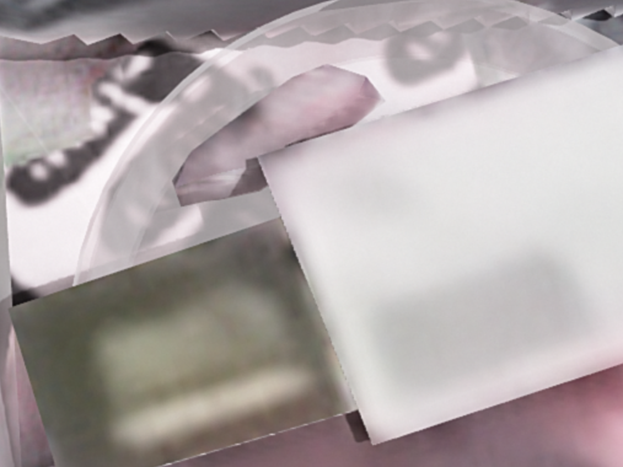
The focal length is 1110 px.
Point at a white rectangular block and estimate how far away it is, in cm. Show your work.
Position in the image: (417, 318)
Endpoints: (337, 131), (427, 427)
Span in the image = sqrt((427 - 337)^2 + (427 - 131)^2) = 309 px
Physical span ≈ 3.7 cm
Depth = focal length * physical span / span in the image = 1110 * 3.7 / 309 = 13.3 cm
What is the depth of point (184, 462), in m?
0.131
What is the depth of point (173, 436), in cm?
12.7
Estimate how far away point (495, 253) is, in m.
0.133
